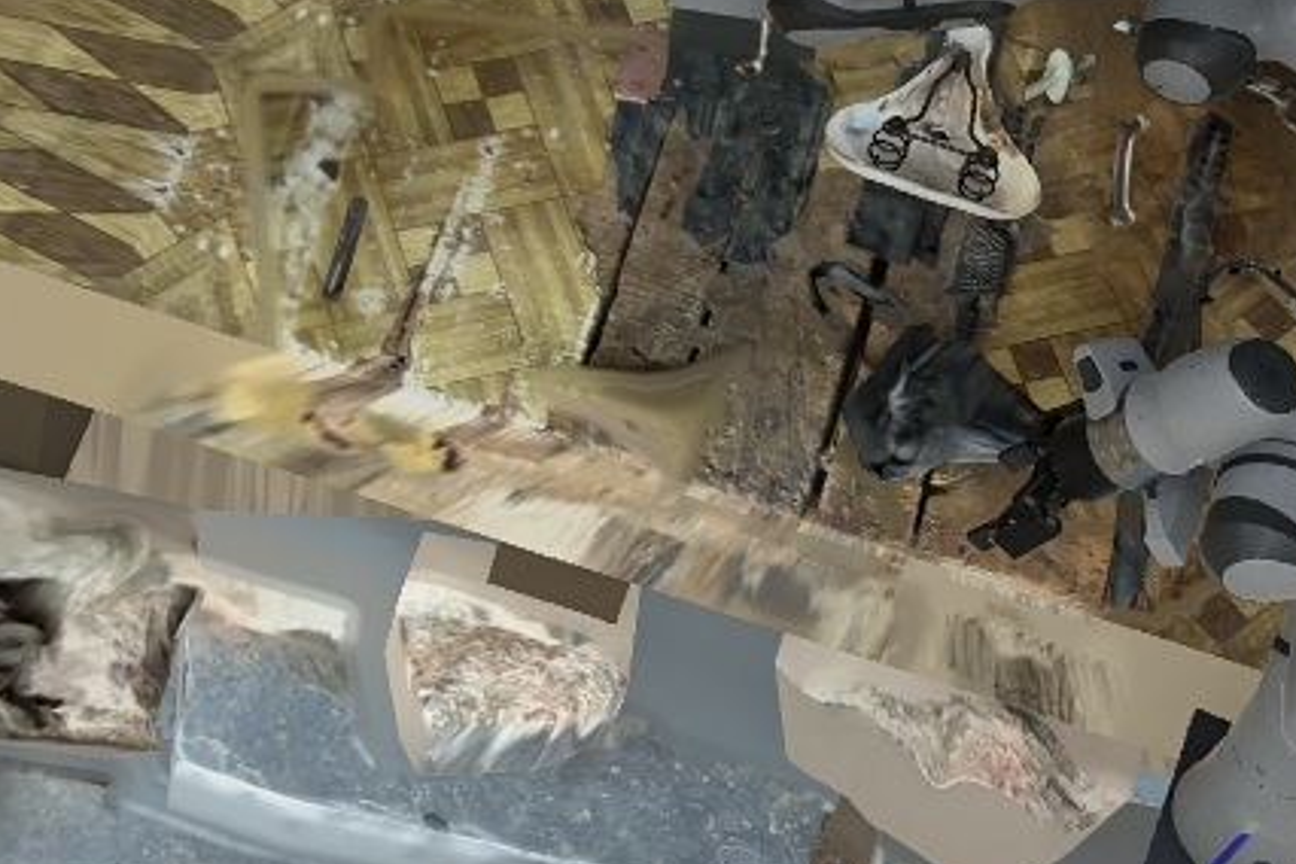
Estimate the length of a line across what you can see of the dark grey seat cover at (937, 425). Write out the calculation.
True size ~ 14.2 cm
Endpoints: (875, 368), (978, 462)
Size in the image = sqrt((978 - 875)**2 + (462 - 368)**2) = 139 px
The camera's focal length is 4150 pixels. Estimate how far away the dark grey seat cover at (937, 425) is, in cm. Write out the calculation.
Depth = focal length * true size / size in the image = 4150 * 14.2 / 139 = 424.0 cm
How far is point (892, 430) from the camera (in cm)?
410.1
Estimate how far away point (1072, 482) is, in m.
3.488
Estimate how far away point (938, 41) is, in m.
4.428
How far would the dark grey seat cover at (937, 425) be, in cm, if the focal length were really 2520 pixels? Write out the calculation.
Depth = focal length * true size / size in the image = 2520 * 14.2 / 139 = 257.4 cm
